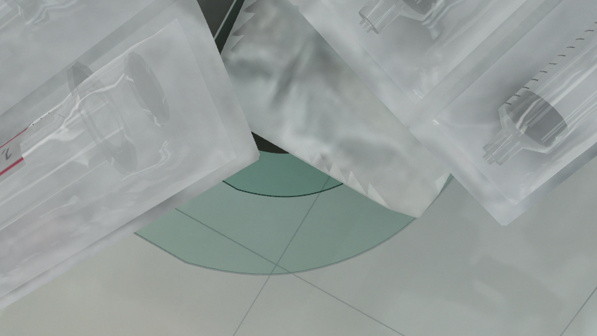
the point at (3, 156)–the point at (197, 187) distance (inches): 2.3
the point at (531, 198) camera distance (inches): 6.2
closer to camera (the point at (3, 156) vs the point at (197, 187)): point at (3, 156)
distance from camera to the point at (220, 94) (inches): 6.1
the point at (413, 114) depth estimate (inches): 6.1
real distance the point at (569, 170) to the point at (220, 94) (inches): 4.6
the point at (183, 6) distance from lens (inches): 6.0
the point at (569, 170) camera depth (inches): 6.0
